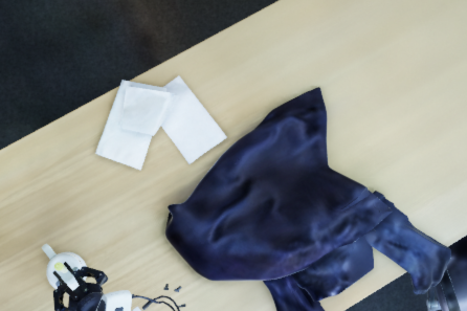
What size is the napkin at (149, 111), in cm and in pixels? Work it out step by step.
Real span ≈ 10.8 cm
Opposite edges: (123, 107), (167, 115)
Span in the image = √((167 - 123)² + (115 - 107)²) = 45 px
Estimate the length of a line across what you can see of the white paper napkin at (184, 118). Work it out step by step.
Real span ≈ 11.3 cm
Opposite edges: (166, 133), (202, 106)
Span in the image = √((202 - 166)² + (133 - 106)²) = 45 px
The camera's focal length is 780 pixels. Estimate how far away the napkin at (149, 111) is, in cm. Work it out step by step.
Distance = focal length × real span / span in the image = 780 × 10.8 / 45 = 187.2 cm
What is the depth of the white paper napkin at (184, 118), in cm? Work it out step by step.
Distance = focal length × real span / span in the image = 780 × 11.3 / 45 = 195.9 cm
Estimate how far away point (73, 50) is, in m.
2.674
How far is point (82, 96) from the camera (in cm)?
266.1
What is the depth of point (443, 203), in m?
2.002
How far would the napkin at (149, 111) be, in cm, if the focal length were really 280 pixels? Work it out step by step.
Distance = focal length × real span / span in the image = 280 × 10.8 / 45 = 67.2 cm
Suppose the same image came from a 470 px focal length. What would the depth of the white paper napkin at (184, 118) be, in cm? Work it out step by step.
Distance = focal length × real span / span in the image = 470 × 11.3 / 45 = 118.0 cm
